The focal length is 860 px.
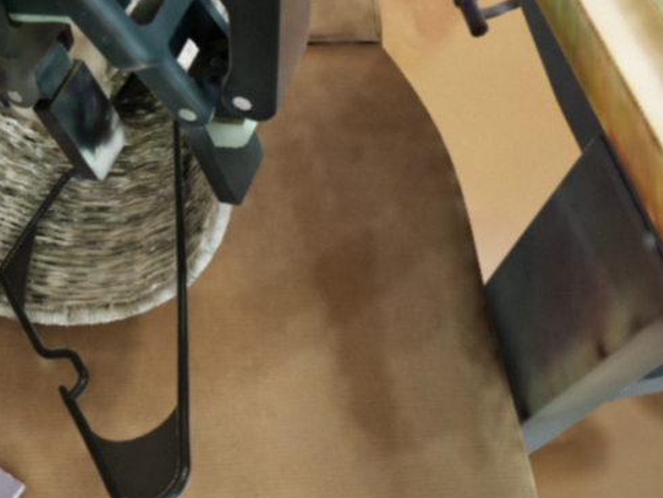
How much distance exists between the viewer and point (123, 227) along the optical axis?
606 mm

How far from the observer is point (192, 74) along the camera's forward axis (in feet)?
0.713

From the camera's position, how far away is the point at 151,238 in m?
0.585

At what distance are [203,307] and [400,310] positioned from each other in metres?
0.142

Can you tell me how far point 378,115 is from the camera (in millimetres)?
716

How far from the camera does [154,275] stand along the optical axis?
1.839 feet

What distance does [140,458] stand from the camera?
1.438ft

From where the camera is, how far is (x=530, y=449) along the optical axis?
756 millimetres

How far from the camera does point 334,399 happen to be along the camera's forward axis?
1.957 feet

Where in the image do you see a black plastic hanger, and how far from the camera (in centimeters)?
[144,487], 42.6 centimeters

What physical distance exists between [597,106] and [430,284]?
232 millimetres

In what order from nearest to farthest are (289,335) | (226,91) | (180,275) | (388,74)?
(226,91) → (180,275) → (289,335) → (388,74)

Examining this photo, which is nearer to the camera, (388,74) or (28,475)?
(28,475)

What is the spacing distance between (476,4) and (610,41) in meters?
0.162

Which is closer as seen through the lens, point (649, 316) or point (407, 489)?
point (649, 316)

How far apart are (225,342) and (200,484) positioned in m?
0.098

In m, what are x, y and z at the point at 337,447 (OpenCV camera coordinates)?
(0.002, 0.131, 0.583)

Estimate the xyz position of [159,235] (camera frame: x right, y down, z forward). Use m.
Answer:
(-0.118, -0.009, 0.580)
